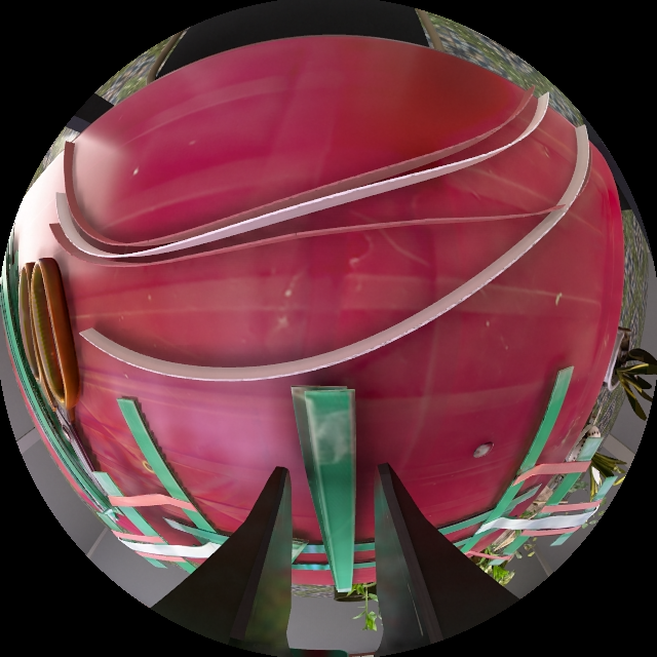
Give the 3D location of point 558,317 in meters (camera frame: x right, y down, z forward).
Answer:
(0.101, -0.005, 0.064)

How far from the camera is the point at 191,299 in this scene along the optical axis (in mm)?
66

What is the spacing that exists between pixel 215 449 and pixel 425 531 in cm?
8.7

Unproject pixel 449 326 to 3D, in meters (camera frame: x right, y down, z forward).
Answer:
(0.039, 0.000, 0.067)

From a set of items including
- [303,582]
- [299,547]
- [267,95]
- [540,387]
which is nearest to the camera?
[267,95]

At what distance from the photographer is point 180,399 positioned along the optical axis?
0.252 ft

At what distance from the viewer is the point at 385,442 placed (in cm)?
7.9

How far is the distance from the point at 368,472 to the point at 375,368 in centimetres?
5.1

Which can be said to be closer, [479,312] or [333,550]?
[479,312]

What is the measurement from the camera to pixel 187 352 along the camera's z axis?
7.1 centimetres

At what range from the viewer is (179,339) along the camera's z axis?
2.76 inches

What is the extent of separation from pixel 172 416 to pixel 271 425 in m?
0.05

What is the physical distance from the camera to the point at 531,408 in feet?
0.25

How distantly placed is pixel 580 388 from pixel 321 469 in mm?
157

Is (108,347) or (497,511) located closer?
(108,347)

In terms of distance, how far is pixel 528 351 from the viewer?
68 millimetres

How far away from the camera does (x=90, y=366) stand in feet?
0.25
